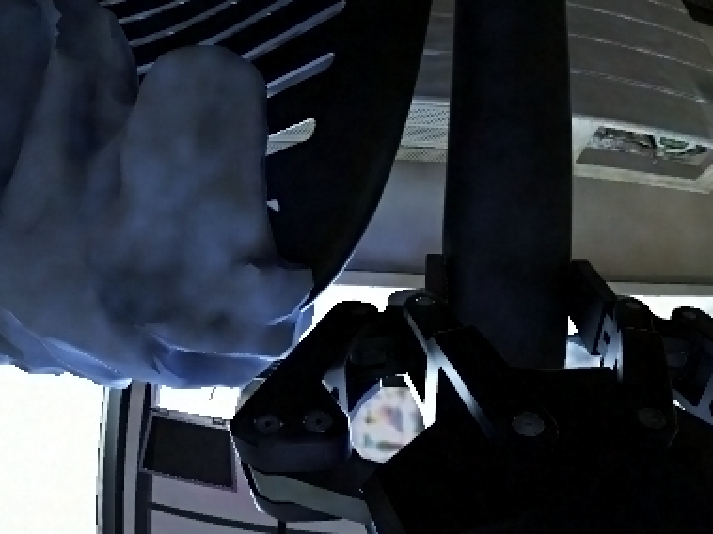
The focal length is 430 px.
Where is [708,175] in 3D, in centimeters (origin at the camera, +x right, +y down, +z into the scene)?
(48.4, -12.6, 45.0)

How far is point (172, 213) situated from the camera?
15.8 centimetres

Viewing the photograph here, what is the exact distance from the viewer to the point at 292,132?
48.8 centimetres

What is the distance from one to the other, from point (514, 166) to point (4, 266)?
9.56 inches

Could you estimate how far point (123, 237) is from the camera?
16.1 cm

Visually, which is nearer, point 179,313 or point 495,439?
point 495,439

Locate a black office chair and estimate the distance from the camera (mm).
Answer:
(484, 209), 154 mm

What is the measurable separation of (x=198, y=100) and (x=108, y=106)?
8.7 cm

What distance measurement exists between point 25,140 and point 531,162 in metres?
0.267

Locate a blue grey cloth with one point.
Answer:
[149, 204]

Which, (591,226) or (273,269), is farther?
(591,226)

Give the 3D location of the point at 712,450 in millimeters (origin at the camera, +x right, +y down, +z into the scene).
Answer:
(71, 39, 61)

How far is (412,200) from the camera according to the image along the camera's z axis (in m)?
0.523

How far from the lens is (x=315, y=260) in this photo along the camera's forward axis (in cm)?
14.8

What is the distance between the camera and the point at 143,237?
0.162 m

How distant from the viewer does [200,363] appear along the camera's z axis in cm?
18.8

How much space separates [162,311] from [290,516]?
104 mm

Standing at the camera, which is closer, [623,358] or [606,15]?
[623,358]

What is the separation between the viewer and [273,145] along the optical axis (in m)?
0.516
